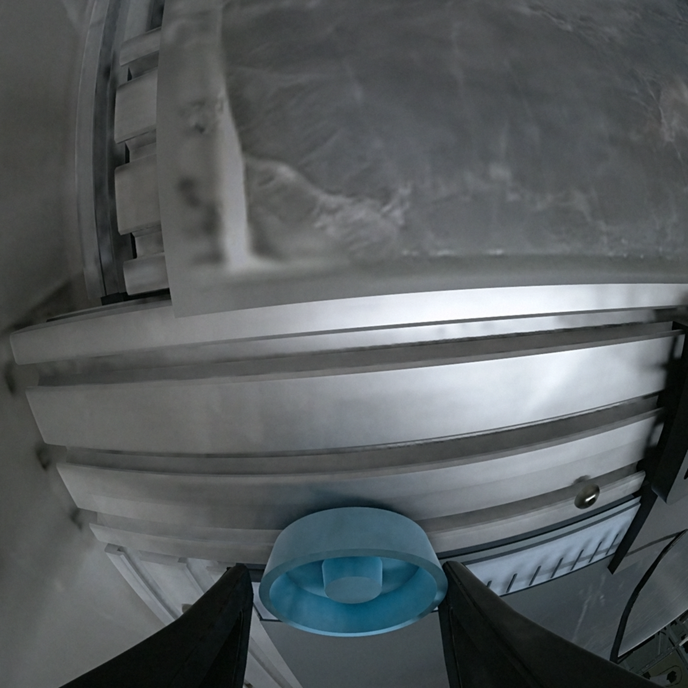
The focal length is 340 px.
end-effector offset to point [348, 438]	0.1 centimeters to the right / 4.8 centimeters up / 0.9 centimeters forward.
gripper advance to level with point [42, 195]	3.3 centimeters.
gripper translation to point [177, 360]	4.5 centimeters to the left / 6.5 centimeters up / 1.6 centimeters forward.
